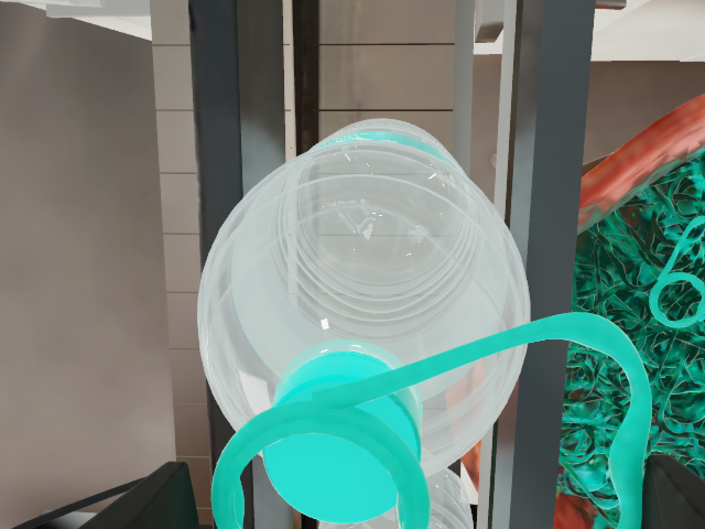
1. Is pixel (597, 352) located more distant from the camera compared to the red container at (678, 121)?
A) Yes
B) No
A
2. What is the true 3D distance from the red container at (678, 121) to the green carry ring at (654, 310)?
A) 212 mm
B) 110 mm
B
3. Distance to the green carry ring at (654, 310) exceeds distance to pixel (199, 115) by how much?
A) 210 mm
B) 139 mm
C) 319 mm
B
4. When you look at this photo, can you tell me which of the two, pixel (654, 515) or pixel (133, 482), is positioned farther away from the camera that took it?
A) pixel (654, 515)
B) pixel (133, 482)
B
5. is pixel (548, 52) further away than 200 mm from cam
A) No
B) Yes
B
